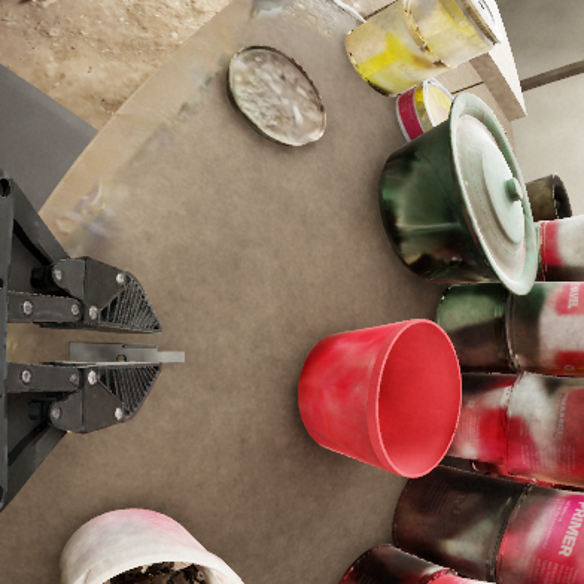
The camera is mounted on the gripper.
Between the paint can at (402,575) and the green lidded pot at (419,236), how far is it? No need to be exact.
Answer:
Around 12 in.
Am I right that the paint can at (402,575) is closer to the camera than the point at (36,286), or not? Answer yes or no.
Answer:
No
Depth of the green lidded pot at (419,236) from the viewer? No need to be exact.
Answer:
The camera is 14 in from the green lidded pot at (419,236).
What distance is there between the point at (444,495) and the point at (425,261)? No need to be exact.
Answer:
Estimated: 9 in.
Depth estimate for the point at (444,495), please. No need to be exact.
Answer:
13 in.
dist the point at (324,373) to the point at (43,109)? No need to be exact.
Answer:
It comes to 25 in.
